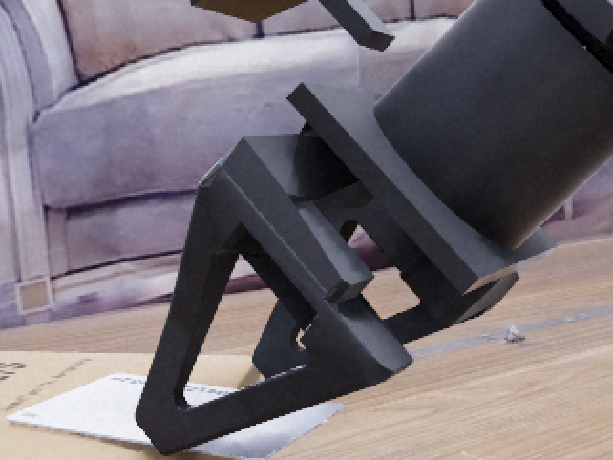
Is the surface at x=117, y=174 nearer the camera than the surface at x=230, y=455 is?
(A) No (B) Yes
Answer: (A)
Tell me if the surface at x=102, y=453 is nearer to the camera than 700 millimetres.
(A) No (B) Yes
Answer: (B)
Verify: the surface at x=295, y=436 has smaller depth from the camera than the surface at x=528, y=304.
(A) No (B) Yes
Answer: (B)
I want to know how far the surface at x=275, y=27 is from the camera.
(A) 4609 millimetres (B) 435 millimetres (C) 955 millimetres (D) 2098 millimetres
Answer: (C)
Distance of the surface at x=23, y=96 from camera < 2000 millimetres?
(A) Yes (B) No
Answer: (A)
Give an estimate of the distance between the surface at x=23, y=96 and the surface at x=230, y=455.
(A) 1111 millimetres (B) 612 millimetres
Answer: (B)
